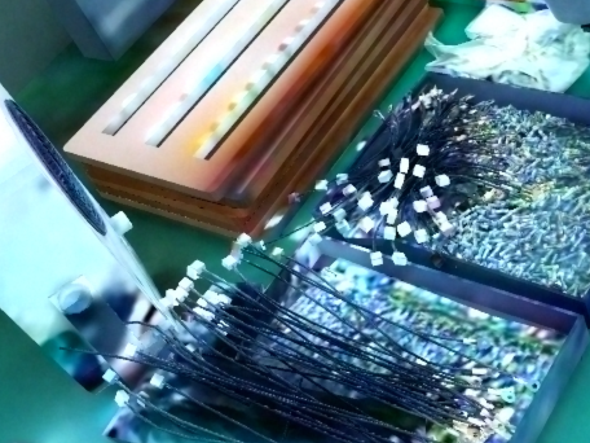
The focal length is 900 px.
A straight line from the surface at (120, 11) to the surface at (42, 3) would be 0.152 metres long.
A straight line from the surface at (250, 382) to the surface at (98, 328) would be 0.111 metres long.
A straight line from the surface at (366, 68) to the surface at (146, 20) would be 0.375 metres long.
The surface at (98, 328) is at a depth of 0.609 metres.
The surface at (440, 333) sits 0.596 metres from the camera.
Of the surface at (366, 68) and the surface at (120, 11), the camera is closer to the surface at (366, 68).
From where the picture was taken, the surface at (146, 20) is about 1.051 metres away.
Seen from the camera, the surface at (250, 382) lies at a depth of 0.586 metres.
